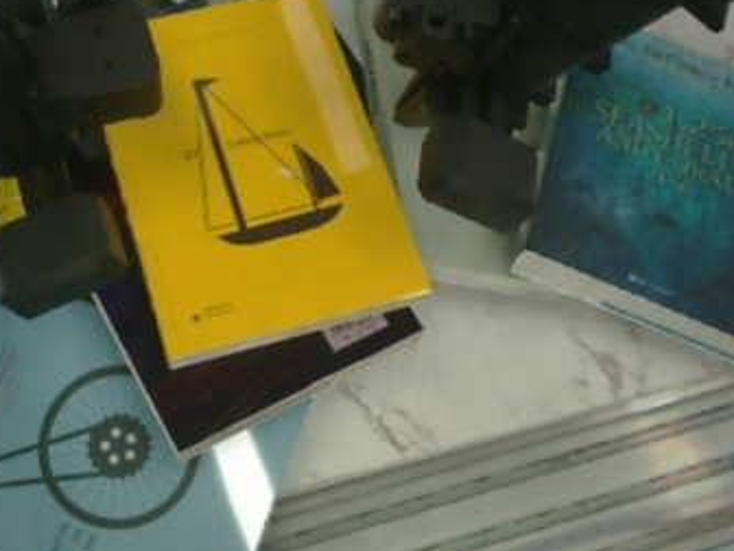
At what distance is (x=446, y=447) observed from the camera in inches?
32.01

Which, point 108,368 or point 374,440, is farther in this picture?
point 374,440

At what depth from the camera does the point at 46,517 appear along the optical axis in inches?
29.09

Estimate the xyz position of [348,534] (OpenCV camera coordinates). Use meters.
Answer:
(-0.011, 0.148, 0.780)

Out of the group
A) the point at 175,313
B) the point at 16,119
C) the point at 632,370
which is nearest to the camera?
the point at 16,119

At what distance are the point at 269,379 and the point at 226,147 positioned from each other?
13.8 centimetres

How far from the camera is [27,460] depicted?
74.4cm

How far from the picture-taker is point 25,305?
639mm

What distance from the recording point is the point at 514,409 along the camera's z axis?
32.65 inches

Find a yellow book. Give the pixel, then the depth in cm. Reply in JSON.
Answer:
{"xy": [228, 171], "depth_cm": 76.7}

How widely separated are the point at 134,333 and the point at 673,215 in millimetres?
337

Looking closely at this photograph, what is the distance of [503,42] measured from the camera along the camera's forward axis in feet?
2.191

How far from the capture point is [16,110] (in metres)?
0.616

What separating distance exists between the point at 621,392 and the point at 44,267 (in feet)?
1.253

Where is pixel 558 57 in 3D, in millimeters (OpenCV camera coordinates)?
(94, -107, 669)

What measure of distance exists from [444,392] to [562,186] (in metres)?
0.143

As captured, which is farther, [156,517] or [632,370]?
[632,370]

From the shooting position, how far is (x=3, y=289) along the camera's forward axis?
2.078 feet
